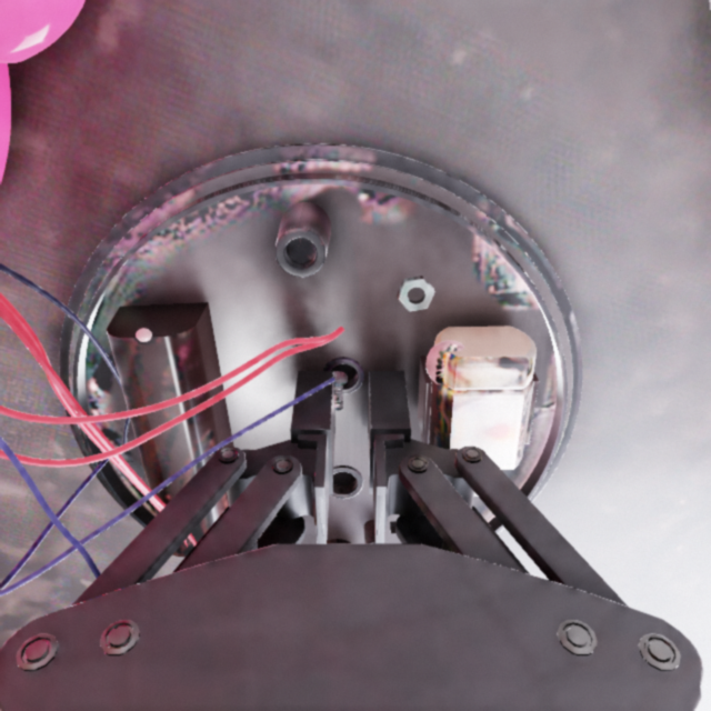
depth at the nut located at x=421, y=279: 13 cm.
lens-to-spot at x=578, y=210 distance: 12 cm.
real distance the spot at x=250, y=533 to the spot at x=347, y=306: 5 cm.
the spot at x=250, y=533 camera depth: 10 cm.
distance from camera to the spot at x=49, y=132: 12 cm.
straight-line distance the spot at x=578, y=210 to the nut located at x=421, y=279: 3 cm.
